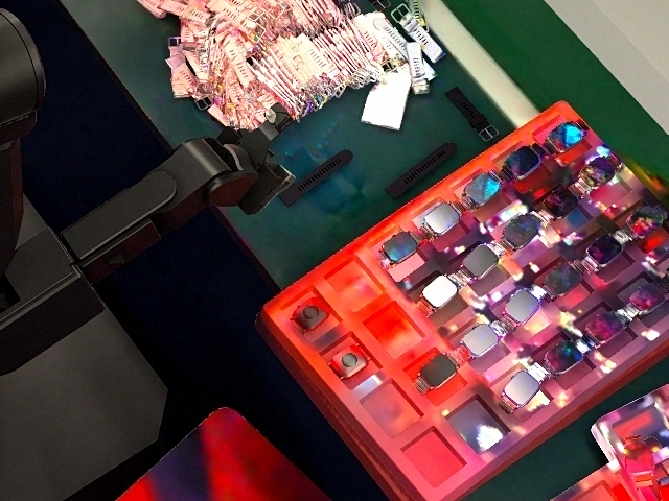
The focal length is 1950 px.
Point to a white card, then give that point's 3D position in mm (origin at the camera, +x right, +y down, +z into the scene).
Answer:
[388, 115], at (74, -187, 2699)

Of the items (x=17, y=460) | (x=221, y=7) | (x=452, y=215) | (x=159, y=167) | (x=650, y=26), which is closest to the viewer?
(x=650, y=26)

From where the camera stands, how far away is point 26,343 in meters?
2.327

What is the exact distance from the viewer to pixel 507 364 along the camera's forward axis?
2.470m

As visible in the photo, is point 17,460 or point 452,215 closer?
point 452,215

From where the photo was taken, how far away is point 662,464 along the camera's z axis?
2411 mm

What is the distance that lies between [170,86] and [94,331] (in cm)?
54.8

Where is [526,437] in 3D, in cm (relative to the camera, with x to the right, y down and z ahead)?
(23.8, 23.3, 243.0)

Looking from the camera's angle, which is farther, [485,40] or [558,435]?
[485,40]

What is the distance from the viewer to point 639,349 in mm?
2483

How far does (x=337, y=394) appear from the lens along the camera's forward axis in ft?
8.017

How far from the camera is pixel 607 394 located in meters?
2.511

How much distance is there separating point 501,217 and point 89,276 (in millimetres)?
559

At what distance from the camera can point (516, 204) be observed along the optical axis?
257.6 cm

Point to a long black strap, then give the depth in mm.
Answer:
[290,197], 2633 mm

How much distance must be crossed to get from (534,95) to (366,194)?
0.290 meters

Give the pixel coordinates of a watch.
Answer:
(482,259)

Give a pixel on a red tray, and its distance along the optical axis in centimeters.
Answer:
(370, 460), 243.6 centimeters

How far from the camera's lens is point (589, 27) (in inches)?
69.97

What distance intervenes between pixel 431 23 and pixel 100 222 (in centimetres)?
66.7

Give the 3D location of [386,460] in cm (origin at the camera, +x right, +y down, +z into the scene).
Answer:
(6.4, 26.1, 242.0)
